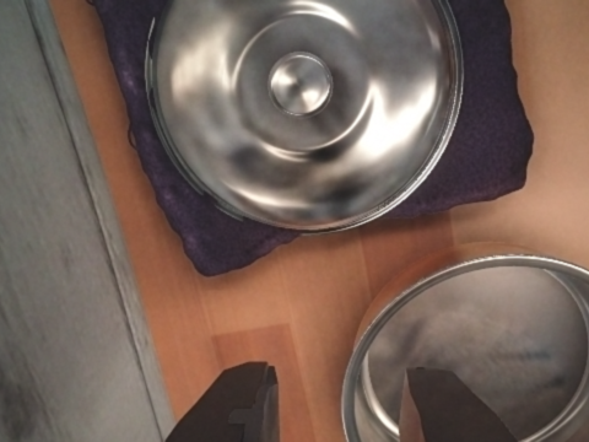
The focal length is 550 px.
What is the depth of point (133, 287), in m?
0.182
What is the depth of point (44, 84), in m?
0.150
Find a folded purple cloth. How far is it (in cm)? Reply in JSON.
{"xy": [474, 146], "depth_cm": 16.3}
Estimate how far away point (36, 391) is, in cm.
12.3
